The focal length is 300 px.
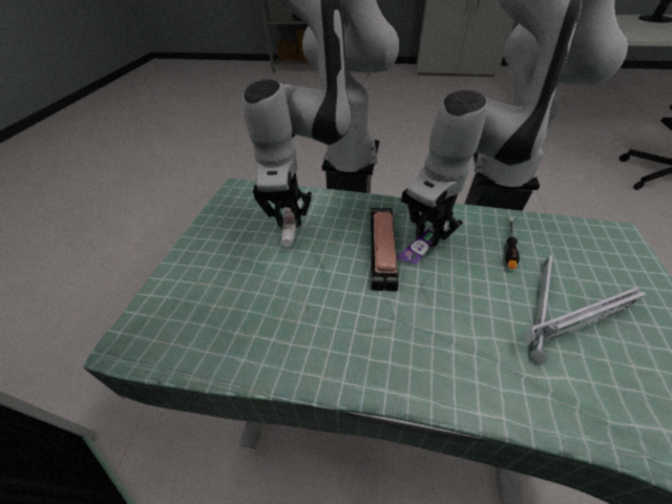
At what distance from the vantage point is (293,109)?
0.613m

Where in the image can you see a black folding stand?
[380,285]

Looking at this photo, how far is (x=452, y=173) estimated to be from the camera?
1.903 feet

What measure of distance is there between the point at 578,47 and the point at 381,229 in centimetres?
55.6

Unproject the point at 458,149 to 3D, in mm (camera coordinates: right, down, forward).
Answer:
(218, -182, 542)

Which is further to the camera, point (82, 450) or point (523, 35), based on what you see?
point (82, 450)

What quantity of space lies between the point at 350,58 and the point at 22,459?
1.270m

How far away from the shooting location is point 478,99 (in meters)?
0.511

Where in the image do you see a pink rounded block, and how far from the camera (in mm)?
[383,261], 695 mm

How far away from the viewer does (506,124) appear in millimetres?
547

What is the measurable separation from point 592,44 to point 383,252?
603 millimetres

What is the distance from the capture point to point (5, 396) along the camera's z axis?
866 millimetres

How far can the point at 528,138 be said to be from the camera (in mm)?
533

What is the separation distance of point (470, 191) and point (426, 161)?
22.16 inches

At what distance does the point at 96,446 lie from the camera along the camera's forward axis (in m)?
1.103

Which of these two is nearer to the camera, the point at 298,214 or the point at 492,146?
the point at 492,146

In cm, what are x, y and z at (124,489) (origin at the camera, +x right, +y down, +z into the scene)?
(-69.7, 78.3, 100.1)

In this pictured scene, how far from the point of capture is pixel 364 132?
0.938 m

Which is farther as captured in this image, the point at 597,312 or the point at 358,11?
the point at 358,11
